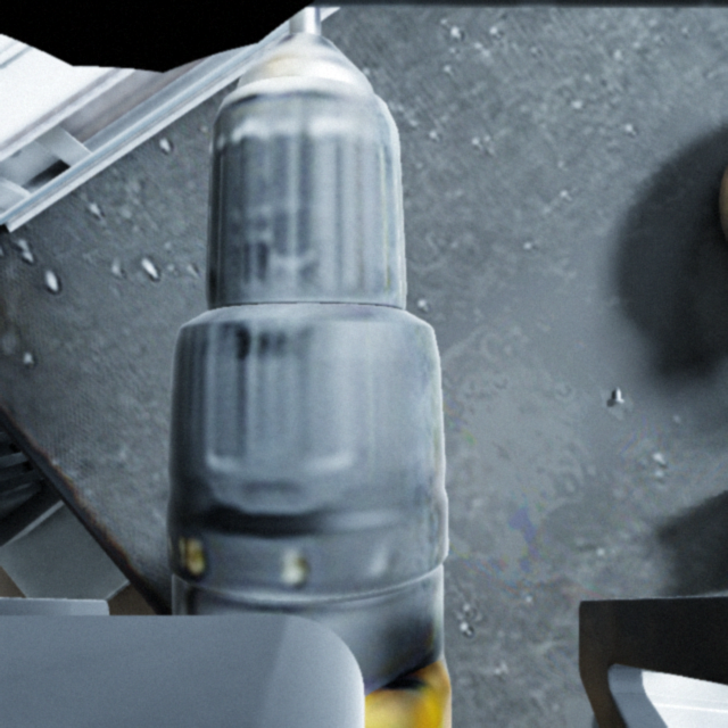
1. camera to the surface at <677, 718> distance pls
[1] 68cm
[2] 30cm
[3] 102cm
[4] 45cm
[2]
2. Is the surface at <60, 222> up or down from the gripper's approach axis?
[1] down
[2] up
[2]
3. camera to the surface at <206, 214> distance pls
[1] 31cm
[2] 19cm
[1]
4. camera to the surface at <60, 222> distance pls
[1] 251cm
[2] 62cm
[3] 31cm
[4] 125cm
[3]
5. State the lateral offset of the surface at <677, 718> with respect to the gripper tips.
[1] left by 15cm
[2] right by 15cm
[2]
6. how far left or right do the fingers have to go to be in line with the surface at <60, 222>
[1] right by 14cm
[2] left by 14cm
[2]
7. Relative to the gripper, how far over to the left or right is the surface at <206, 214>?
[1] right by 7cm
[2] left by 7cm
[2]
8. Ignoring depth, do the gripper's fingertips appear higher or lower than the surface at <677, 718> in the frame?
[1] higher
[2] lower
[1]
